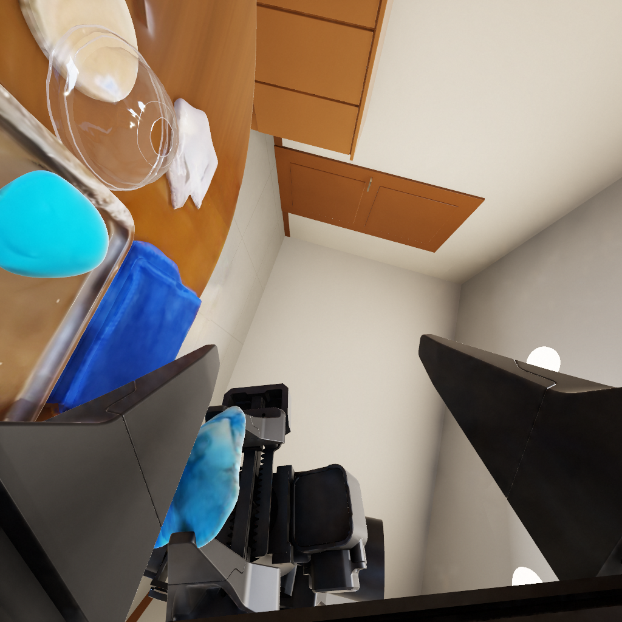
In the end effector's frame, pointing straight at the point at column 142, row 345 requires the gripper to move down.
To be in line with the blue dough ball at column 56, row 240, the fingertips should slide 0.128m to the left.
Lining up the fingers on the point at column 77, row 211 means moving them 0.122m to the left and 0.056m up.
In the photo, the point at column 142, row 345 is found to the left of the gripper.
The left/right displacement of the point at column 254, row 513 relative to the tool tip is 0.044m to the left.
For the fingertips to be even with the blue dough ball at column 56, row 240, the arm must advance 0.044m.
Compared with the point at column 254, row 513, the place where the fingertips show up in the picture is higher.
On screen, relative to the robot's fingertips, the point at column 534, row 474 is lower.
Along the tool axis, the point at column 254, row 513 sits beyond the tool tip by 0.029m.
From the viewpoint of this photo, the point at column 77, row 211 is 0.133m away.
